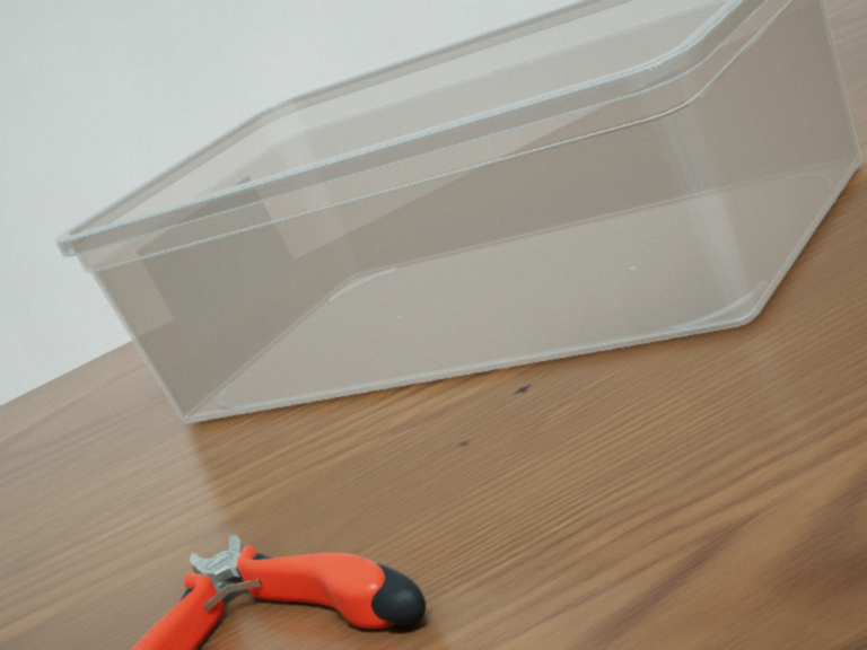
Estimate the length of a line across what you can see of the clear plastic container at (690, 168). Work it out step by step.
True size ≈ 32.6 cm
Opposite edges: (81, 265), (854, 128)
Size in the image = √((854 - 81)² + (265 - 128)²) = 785 px
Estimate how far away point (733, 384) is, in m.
0.484
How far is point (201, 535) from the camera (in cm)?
55.1
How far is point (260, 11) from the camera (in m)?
0.876
